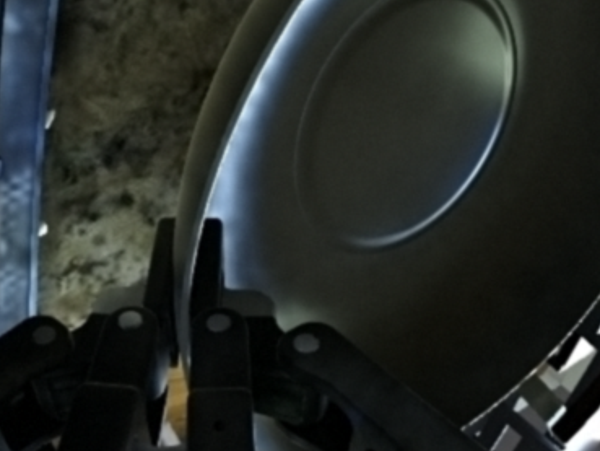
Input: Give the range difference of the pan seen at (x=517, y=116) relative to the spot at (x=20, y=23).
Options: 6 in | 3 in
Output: 6 in
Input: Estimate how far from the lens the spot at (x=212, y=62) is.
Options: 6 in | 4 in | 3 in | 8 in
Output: 8 in
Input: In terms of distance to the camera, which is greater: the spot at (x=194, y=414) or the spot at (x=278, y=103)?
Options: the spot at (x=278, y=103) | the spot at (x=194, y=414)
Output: the spot at (x=278, y=103)
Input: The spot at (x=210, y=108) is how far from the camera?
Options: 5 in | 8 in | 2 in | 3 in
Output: 5 in
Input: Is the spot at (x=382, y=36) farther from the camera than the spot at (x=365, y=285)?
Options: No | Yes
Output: No
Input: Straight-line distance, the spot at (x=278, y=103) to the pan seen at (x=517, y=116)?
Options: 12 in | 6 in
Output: 6 in
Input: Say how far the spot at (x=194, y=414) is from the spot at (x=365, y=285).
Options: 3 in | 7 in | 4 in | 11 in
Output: 7 in
